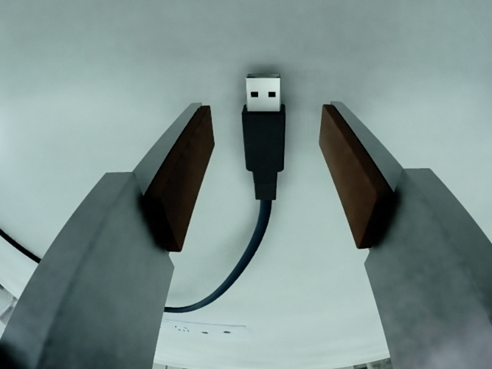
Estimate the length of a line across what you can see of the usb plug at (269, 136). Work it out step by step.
Real size ≈ 1.5 cm
Edges: (243, 136), (285, 136)
Size in the image = 285 - 243 = 42 px
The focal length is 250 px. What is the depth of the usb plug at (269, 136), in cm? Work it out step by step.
Distance = focal length · real size / size in the image = 250 · 1.5 / 42 = 8.9 cm
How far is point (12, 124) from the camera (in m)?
0.086
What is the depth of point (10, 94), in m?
0.075
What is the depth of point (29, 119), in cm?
8.6
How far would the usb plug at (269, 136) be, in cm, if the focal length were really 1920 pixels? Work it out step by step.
Distance = focal length · real size / size in the image = 1920 · 1.5 / 42 = 68.6 cm
